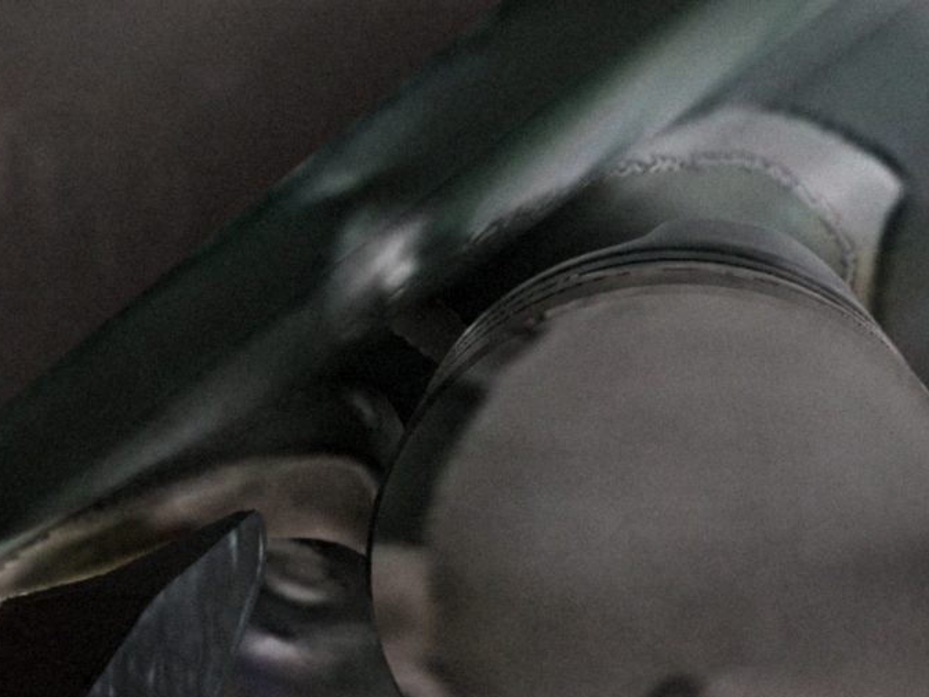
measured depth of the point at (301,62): 7.1 inches
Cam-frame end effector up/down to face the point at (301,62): up
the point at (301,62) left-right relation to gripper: left
